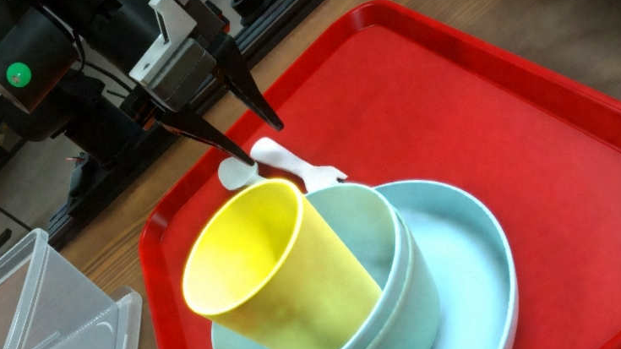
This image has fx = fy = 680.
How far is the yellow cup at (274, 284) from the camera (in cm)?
31.6
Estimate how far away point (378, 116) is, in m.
0.490
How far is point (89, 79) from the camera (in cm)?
73.3
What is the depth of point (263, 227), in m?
0.363
